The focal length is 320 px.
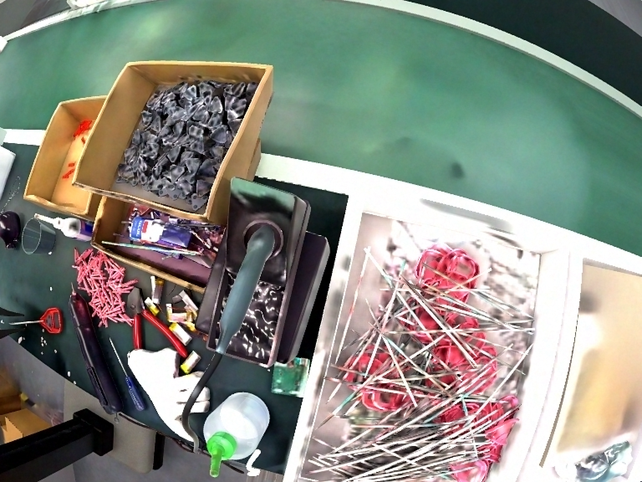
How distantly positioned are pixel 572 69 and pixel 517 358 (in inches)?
23.53

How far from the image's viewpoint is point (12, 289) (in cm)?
41.7

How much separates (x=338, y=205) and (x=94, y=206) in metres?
0.351

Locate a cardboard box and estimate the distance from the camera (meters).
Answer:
(119, 115), 0.343 meters

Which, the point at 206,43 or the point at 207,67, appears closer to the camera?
the point at 207,67

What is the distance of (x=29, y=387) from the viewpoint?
1090 mm

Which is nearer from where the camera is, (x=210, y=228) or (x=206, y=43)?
(x=210, y=228)

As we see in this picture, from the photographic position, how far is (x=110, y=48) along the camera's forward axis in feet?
1.684

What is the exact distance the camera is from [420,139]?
43.6cm

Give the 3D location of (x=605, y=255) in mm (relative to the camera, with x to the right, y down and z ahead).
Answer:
(409, 21, 322)

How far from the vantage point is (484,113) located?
44.1 cm

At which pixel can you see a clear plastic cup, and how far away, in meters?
(35, 241), 0.413 meters

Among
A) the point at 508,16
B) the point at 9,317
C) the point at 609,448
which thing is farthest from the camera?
the point at 508,16

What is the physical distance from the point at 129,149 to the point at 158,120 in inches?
2.11

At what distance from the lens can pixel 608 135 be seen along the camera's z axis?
42.9 centimetres

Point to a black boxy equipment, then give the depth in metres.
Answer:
(304, 296), 0.311 metres

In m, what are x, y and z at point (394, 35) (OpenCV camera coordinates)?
(0.132, -0.371, 0.476)

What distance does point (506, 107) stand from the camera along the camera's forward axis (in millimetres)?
443

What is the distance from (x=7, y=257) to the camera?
429mm

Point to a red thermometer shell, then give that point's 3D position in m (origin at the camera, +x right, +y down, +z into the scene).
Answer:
(56,320), at (-0.460, 0.139, 0.400)

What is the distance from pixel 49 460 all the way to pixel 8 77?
1.210 meters
